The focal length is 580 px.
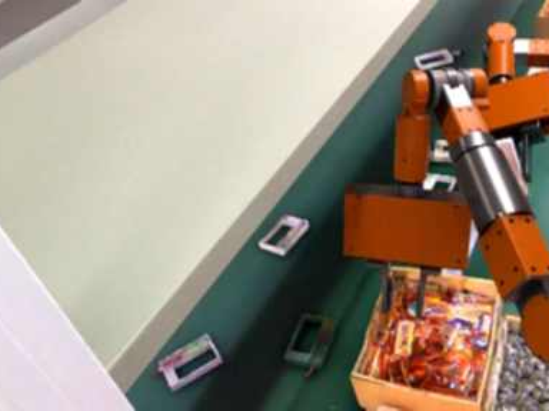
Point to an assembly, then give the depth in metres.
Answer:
(282, 246), 1.073 metres

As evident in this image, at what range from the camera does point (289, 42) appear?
1.982 feet

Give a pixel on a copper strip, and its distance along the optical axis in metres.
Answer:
(409, 328), 0.820 metres

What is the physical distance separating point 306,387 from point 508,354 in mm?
286

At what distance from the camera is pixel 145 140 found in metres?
0.51

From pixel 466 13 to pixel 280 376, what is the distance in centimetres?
126.6

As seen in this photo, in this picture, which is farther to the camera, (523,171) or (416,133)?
(523,171)

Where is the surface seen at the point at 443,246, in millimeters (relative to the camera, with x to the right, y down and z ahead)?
(210, 51, 710)

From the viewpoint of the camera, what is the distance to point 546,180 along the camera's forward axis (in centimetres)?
103.8

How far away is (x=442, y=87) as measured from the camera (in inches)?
26.02

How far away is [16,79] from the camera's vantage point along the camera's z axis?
70.7 centimetres

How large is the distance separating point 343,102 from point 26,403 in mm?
338

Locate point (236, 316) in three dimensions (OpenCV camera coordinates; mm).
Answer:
(-63, 187, 986)

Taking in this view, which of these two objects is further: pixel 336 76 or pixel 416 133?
pixel 416 133

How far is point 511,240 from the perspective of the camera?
53.1 cm

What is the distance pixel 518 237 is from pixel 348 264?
0.49 metres

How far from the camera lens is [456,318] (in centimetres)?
81.5

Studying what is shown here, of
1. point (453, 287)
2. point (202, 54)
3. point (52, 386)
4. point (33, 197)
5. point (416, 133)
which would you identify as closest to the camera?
point (52, 386)

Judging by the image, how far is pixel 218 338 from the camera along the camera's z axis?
3.142ft
